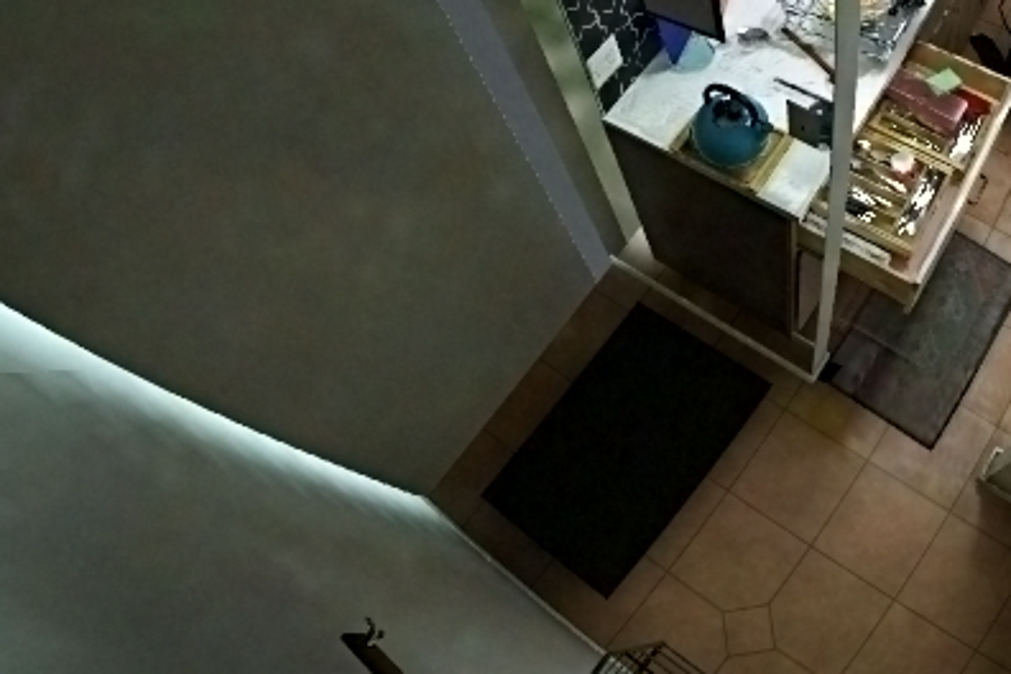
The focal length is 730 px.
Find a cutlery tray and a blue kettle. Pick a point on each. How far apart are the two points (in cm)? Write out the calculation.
Cutlery tray: pixel (871, 231), depth ≈ 184.5 cm
Blue kettle: pixel (708, 139), depth ≈ 179.9 cm
Offset across the image ≈ 51.8 cm
Depth offset = 184.5 - 179.9 = 4.6 cm
Distance = √(offset across the image² + depth offset²) = √(51.8² + 4.6²) = 52.0 cm
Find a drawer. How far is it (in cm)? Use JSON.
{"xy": [917, 274], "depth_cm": 165.4}
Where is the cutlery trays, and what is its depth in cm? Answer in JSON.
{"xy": [876, 123], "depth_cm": 199.2}
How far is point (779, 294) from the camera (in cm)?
227.8
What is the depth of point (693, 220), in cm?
226.8
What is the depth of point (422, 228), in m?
1.934
